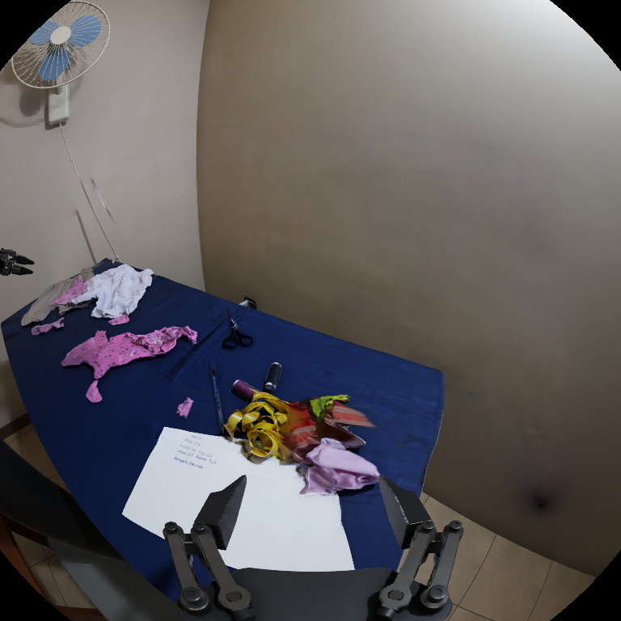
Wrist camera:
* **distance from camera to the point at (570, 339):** 411 millimetres
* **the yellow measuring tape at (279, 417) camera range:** 389 millimetres
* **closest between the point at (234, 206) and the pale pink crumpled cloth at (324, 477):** The pale pink crumpled cloth at (324, 477)
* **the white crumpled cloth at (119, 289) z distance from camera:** 680 millimetres
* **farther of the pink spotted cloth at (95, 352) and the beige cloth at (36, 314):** The beige cloth
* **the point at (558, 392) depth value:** 455 millimetres
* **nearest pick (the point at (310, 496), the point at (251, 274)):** The point at (310, 496)
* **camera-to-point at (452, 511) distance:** 816 millimetres
